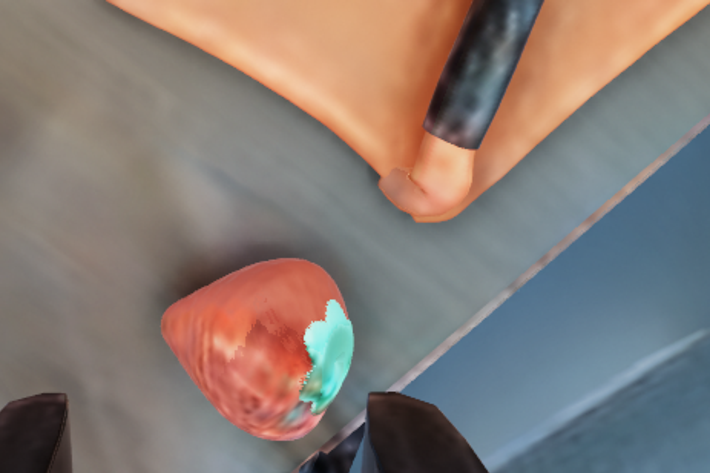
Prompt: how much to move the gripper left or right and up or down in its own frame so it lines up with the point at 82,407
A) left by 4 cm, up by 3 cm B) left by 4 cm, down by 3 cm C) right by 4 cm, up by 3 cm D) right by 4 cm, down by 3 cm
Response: B)

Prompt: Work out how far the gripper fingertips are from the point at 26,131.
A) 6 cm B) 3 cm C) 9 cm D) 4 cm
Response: C)

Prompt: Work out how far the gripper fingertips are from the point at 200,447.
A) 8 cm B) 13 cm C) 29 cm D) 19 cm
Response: A)

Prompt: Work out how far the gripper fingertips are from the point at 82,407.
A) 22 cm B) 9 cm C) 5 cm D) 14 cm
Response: B)

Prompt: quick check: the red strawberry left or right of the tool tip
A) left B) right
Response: B)

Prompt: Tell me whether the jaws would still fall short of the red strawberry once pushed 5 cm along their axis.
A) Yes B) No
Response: B)

